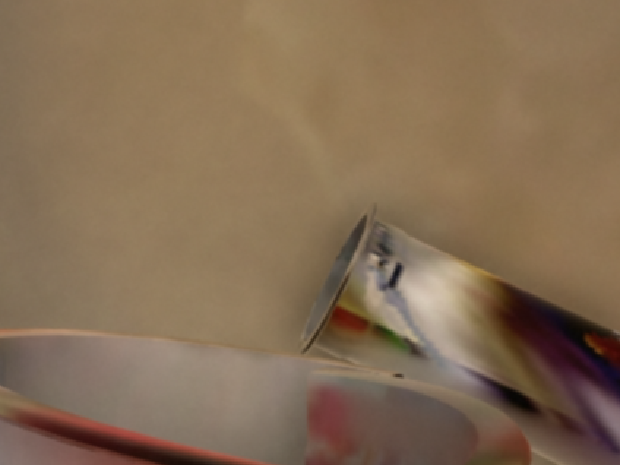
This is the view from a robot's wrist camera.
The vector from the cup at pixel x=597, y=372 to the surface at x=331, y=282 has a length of 72 millimetres.
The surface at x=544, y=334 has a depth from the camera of 228 millimetres.
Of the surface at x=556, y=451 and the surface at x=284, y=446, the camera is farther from the surface at x=556, y=451.
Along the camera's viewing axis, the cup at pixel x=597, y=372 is 227 millimetres out.
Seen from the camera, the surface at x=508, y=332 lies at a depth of 226 millimetres.
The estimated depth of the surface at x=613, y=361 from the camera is 229 millimetres.
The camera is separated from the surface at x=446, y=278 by 228 millimetres.
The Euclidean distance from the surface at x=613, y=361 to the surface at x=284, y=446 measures 147 millimetres.
